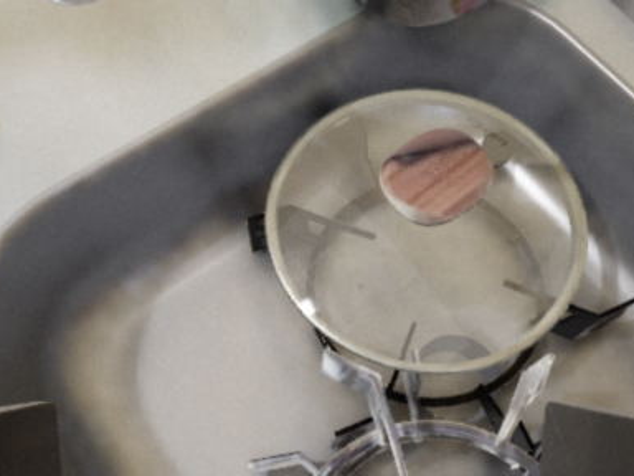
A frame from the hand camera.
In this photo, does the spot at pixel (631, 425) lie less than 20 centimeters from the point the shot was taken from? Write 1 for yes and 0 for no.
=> 1
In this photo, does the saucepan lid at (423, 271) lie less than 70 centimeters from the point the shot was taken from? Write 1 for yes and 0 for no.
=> 1
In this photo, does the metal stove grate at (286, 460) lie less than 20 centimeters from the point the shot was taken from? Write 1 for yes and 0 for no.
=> 0
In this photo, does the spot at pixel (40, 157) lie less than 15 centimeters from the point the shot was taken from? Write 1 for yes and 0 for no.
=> 0
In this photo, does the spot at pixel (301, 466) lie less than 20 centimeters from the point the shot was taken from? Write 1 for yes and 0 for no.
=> 0
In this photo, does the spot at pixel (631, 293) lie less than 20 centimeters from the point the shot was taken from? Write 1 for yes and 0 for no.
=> 0
